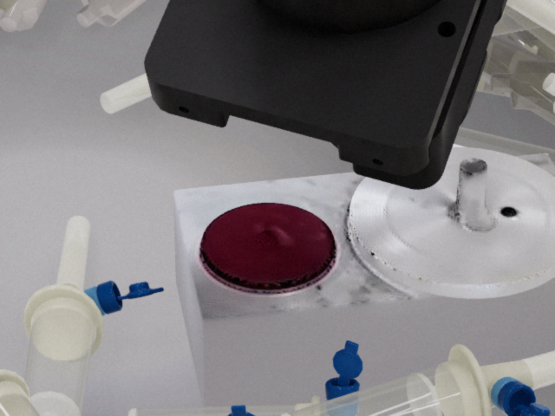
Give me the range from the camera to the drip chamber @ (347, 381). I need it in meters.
0.438

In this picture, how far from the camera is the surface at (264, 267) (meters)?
0.452

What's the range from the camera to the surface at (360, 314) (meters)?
0.448

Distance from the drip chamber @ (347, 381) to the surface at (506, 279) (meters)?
0.043

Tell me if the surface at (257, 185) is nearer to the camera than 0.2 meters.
no

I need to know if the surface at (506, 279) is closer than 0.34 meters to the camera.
no

